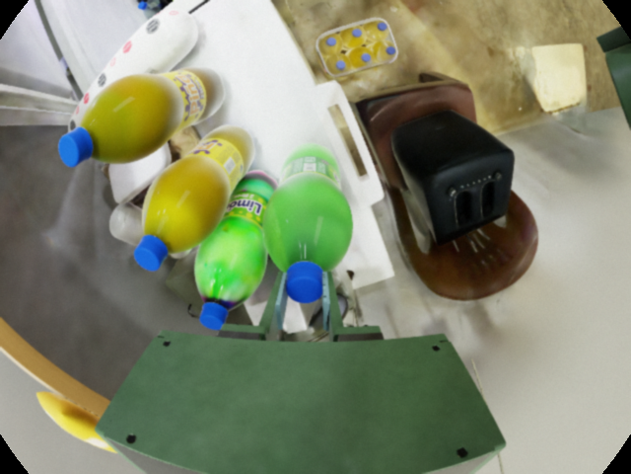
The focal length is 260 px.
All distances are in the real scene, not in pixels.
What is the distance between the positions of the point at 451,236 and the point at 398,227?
17.0cm

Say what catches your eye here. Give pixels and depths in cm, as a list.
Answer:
- yellow soda bottle (185, 93): 25.2 cm
- black appliance (444, 148): 54.5 cm
- brown chair (474, 276): 60.0 cm
- green soda bottle (302, 216): 22.1 cm

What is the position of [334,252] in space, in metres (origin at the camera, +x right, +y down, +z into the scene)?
(0.017, 0.013, 0.224)

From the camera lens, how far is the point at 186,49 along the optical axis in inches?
12.14

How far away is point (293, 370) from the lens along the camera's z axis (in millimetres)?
99

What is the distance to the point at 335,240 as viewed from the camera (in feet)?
0.738

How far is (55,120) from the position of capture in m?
0.286

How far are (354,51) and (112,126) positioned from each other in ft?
2.879

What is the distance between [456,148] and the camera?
1.725 feet

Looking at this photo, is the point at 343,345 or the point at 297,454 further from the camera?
the point at 343,345

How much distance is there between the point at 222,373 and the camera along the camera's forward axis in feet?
0.308

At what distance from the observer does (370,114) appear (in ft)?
2.340

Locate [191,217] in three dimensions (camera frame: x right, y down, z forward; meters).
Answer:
(-0.123, -0.019, 0.235)

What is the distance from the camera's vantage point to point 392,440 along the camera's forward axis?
6.5 cm

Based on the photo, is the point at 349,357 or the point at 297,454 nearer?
the point at 297,454

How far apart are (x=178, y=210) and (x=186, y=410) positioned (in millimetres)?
196

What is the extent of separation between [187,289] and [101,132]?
488 millimetres
